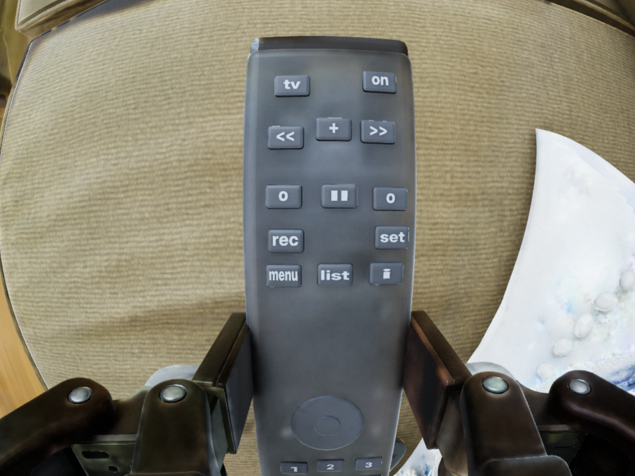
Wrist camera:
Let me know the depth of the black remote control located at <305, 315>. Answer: 81 mm
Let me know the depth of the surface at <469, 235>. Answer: 213 mm
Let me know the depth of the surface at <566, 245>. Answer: 155 mm
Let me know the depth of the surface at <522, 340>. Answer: 167 mm
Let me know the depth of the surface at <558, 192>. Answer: 172 mm
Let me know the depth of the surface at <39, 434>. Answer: 31 mm
